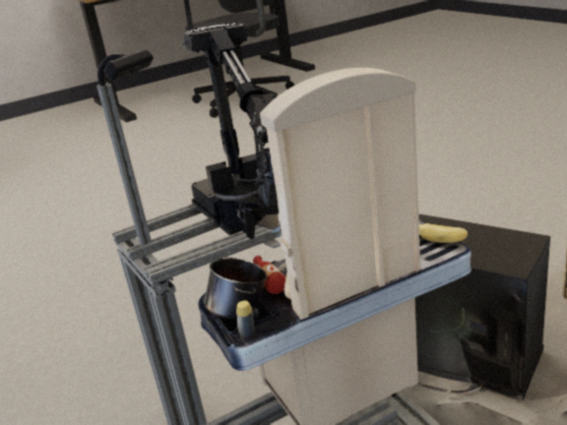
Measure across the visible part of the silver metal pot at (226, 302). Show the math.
True size ~ 8.8 cm
Edge pixels: (207, 283), (261, 295)
Size in pixels = sqrt((261 - 207)**2 + (295 - 283)**2) = 55 px
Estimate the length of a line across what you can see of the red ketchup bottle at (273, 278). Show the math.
True size ~ 6.2 cm
Edge pixels: (265, 261), (280, 293)
Size in pixels = sqrt((280 - 265)**2 + (293 - 261)**2) = 35 px
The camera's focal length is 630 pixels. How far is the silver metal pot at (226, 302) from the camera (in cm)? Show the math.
Depth = focal length * true size / size in pixels = 630 * 8.8 / 55 = 100.8 cm
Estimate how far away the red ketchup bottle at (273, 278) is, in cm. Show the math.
Depth = focal length * true size / size in pixels = 630 * 6.2 / 35 = 111.6 cm
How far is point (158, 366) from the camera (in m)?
1.434
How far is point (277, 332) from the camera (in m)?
0.962
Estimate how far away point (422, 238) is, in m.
1.161
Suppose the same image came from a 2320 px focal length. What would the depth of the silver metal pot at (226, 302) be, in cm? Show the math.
Depth = focal length * true size / size in pixels = 2320 * 8.8 / 55 = 371.2 cm
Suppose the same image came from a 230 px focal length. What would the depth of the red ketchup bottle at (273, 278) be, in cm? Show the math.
Depth = focal length * true size / size in pixels = 230 * 6.2 / 35 = 40.7 cm
